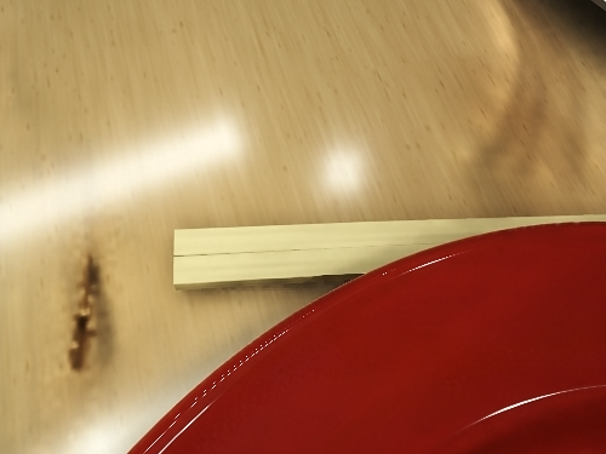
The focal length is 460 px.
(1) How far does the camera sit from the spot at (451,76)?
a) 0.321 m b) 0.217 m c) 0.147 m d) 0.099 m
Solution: c) 0.147 m
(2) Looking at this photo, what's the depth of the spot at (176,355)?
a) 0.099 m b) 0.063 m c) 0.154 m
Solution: a) 0.099 m
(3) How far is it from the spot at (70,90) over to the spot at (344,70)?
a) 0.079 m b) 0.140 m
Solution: a) 0.079 m
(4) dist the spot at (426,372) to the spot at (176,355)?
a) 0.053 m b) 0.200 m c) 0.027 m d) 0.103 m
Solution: a) 0.053 m
